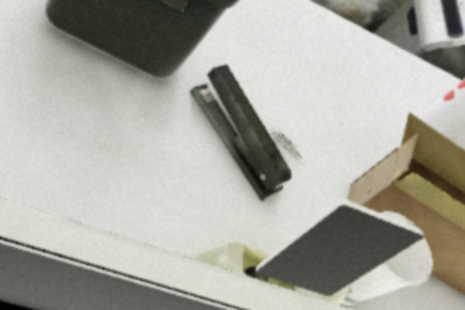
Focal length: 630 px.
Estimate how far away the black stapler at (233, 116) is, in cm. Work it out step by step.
Physical size ≈ 17.0 cm
Edges: (206, 74), (281, 190)
Size in the image = sqrt((281 - 206)^2 + (190 - 74)^2) = 138 px
Distance from the camera = focal length * physical size / size in the image = 630 * 17.0 / 138 = 77.6 cm
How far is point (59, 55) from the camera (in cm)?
72.4
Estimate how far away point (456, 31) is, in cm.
200.1
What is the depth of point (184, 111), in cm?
77.8
